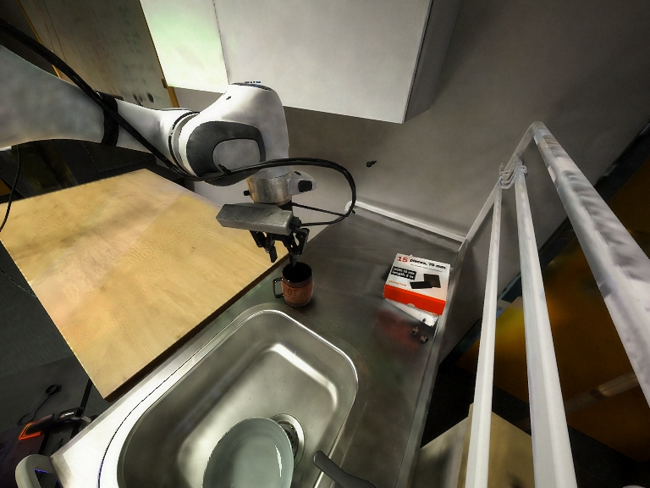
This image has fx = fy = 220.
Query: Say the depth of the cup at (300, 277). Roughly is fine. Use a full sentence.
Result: The picture puts the cup at (300, 277) at a depth of 72 centimetres.
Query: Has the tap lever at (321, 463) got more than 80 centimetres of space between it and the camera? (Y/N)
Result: N
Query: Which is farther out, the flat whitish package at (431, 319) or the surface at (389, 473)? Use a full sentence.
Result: Out of the flat whitish package at (431, 319) and the surface at (389, 473), the one further from the camera is the flat whitish package at (431, 319).
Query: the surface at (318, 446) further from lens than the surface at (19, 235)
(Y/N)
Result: N
